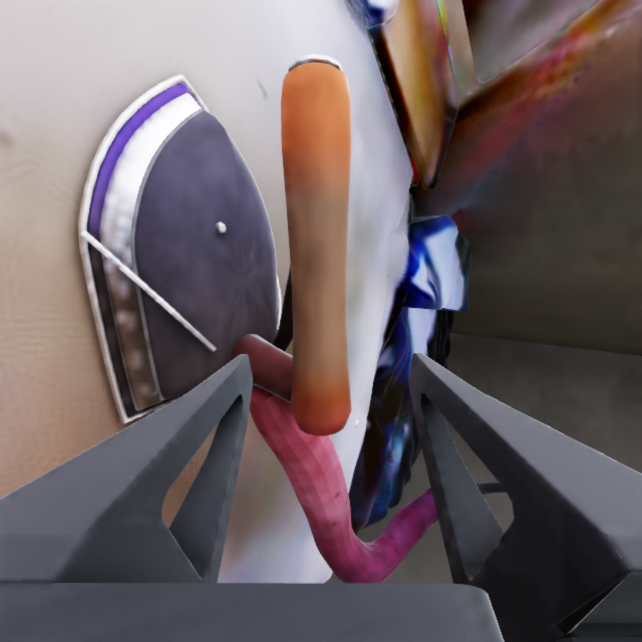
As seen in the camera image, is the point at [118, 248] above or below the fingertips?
above
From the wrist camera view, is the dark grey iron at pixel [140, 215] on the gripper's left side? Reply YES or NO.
YES
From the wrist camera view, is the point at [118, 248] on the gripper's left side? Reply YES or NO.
YES
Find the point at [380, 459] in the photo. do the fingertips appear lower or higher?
higher
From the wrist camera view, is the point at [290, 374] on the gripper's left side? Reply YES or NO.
YES
